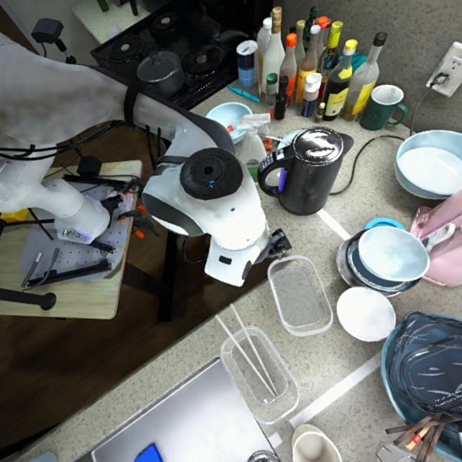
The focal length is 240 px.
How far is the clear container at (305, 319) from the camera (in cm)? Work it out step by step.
Real size ≈ 12.8 cm
Edge pixels: (276, 303), (323, 288)
Size in the image = √((323 - 276)² + (303 - 288)²) = 49 px
Depth = focal length × real size / size in the image = 240 × 12.8 / 49 = 62.7 cm
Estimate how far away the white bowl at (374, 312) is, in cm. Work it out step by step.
Real size ≈ 12.8 cm
Edge pixels: (350, 334), (381, 293)
Size in the image = √((381 - 350)² + (334 - 293)²) = 51 px
Depth = focal length × real size / size in the image = 240 × 12.8 / 51 = 60.2 cm
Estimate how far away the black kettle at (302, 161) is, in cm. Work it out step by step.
Real size ≈ 24.8 cm
Edge pixels: (282, 205), (319, 126)
Size in the image = √((319 - 282)² + (205 - 126)²) = 87 px
Depth = focal length × real size / size in the image = 240 × 24.8 / 87 = 68.4 cm
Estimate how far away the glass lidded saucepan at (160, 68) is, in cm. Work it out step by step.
Real size ≈ 11.6 cm
Edge pixels: (148, 55), (167, 76)
Size in the image = √((167 - 148)² + (76 - 55)²) = 28 px
Depth = focal length × real size / size in the image = 240 × 11.6 / 28 = 99.4 cm
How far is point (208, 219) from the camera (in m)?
0.28
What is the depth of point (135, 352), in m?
1.54
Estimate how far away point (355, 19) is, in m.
0.76
